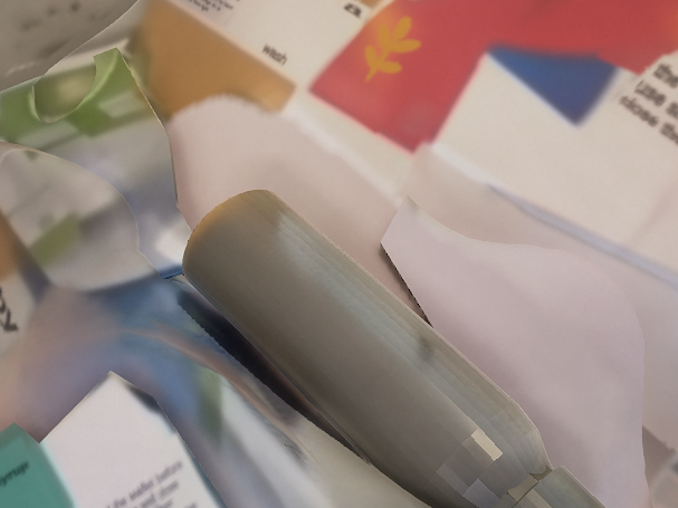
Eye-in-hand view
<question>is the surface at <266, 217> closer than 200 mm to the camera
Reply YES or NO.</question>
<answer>NO</answer>
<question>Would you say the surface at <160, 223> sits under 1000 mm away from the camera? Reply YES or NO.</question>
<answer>YES</answer>
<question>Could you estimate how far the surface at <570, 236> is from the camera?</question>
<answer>around 323 mm</answer>
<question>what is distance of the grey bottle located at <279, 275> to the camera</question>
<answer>around 309 mm</answer>
